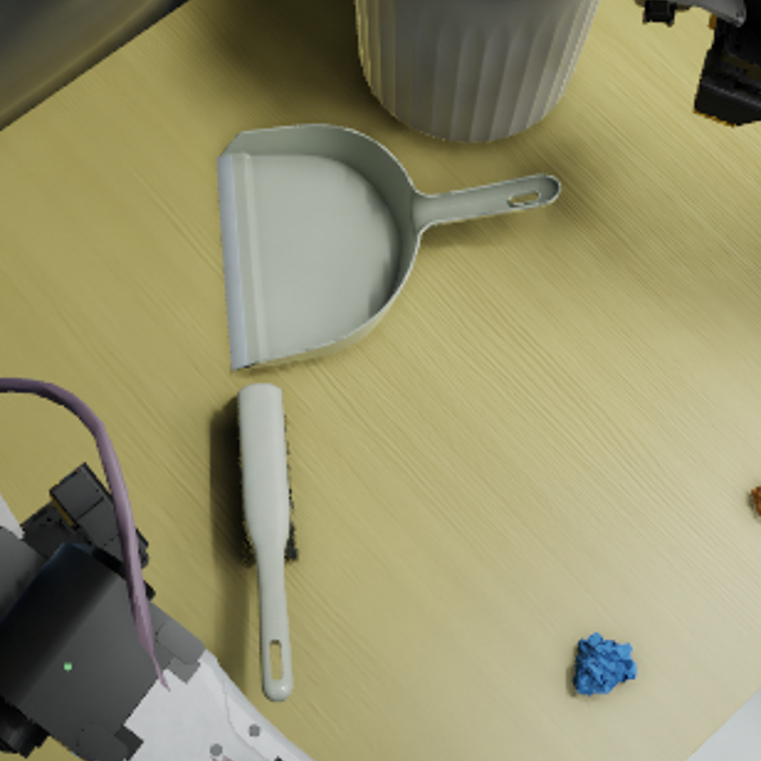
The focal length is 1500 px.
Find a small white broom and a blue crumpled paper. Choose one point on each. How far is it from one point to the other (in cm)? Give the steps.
Small white broom: pixel (273, 475), depth ≈ 116.4 cm
Blue crumpled paper: pixel (596, 651), depth ≈ 114.2 cm
Gap across the image ≈ 28.0 cm
Depth gap = 116.4 - 114.2 = 2.2 cm
Distance = √(gap across the image² + depth gap²) = √(28.0² + 2.2²) = 28.1 cm
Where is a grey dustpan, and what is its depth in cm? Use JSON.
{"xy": [295, 290], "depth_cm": 128.8}
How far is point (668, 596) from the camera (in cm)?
118.7
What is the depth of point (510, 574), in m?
1.193
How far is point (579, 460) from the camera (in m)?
1.231
